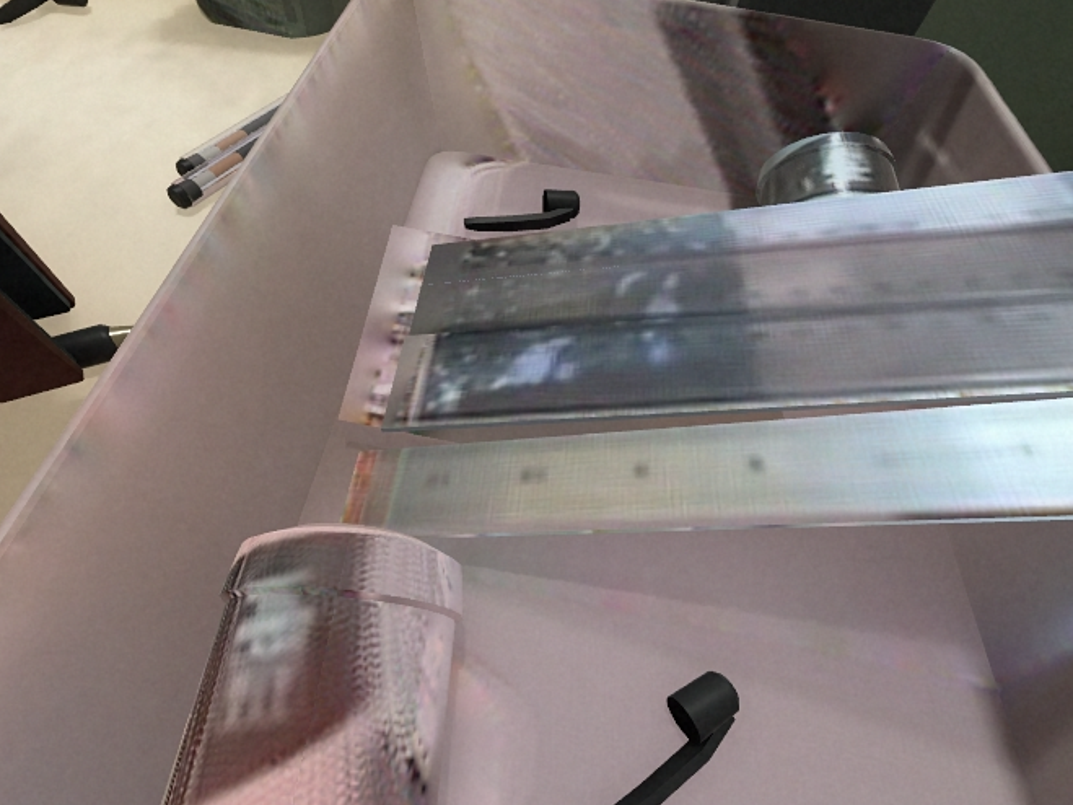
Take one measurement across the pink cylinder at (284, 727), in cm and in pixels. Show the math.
Physical size: about 4.5 cm
Opposite edges: (187, 718), (442, 742)
Size in the image = sqrt((442 - 187)^2 + (742 - 718)^2) = 256 px
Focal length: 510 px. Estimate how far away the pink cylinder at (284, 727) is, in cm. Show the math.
Distance = focal length * physical size / size in the image = 510 * 4.5 / 256 = 9.0 cm
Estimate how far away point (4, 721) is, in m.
0.07
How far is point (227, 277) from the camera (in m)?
0.11
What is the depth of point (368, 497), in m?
0.14
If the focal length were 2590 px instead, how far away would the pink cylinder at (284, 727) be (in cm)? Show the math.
Distance = focal length * physical size / size in the image = 2590 * 4.5 / 256 = 45.5 cm
